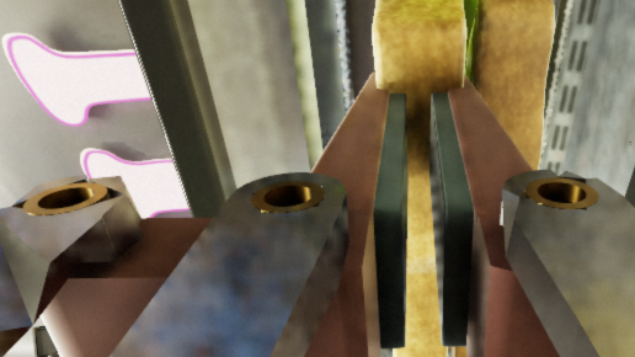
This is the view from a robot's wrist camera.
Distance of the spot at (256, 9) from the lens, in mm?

around 255 millimetres

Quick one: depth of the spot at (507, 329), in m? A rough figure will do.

around 0.04 metres

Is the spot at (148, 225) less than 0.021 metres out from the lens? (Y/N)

N

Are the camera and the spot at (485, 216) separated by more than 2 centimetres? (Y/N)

Y

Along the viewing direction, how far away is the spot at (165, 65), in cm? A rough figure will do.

around 17 centimetres

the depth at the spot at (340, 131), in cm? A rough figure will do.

around 7 centimetres

